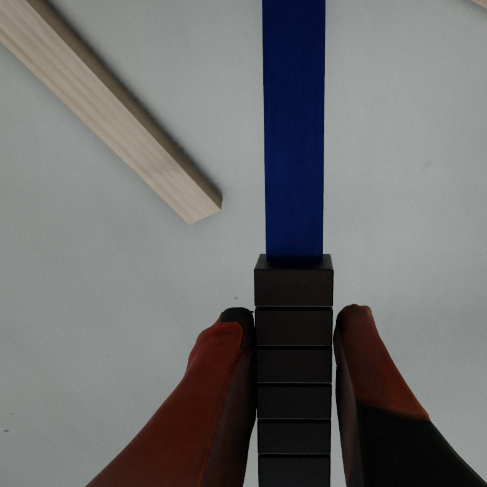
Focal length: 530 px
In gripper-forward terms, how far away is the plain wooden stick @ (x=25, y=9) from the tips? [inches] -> 3.0 inches in the pointing direction.
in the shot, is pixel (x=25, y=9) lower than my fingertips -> No.
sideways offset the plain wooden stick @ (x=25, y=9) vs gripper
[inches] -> It comes to 3.1 inches left.
